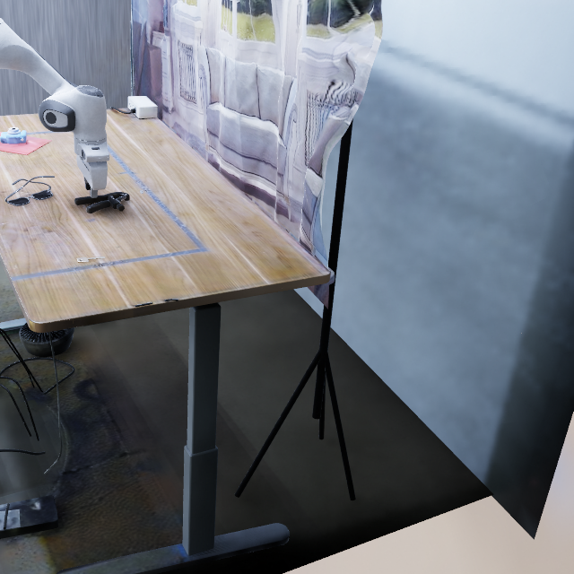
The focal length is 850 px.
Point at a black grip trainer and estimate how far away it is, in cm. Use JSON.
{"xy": [101, 200], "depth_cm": 242.0}
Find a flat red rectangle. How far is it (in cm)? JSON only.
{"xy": [32, 143], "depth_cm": 281.2}
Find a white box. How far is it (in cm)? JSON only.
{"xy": [151, 111], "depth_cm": 313.6}
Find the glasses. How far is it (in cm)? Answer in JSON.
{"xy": [46, 194], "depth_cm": 244.1}
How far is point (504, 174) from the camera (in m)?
2.53
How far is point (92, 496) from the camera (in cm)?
261.5
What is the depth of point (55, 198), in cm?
243.1
